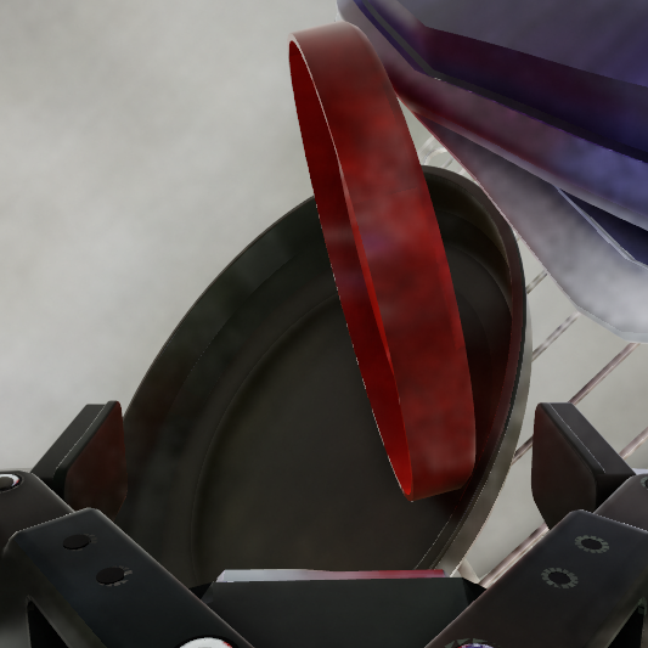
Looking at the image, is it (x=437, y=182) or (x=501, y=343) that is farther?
(x=437, y=182)

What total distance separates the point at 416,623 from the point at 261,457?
294 mm

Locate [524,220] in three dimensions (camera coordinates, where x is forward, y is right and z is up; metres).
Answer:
(0.165, 0.044, 0.023)

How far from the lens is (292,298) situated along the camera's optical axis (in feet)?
1.416

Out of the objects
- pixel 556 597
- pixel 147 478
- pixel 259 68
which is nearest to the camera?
pixel 556 597

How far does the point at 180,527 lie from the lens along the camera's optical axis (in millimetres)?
389

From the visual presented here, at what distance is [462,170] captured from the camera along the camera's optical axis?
455mm

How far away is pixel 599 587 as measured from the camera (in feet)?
0.269

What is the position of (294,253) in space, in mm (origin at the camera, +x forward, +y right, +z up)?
(427, -16, 40)

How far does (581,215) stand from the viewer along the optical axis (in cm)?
15.5

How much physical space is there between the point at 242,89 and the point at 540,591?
0.538 m

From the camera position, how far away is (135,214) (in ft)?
2.028

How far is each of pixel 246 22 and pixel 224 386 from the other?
27.4cm

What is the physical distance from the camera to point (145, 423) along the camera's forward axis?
424mm

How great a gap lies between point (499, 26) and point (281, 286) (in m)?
0.264

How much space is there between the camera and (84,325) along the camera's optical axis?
673mm

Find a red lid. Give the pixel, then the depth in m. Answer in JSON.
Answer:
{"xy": [348, 103], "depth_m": 0.194}

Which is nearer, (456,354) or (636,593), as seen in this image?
(636,593)
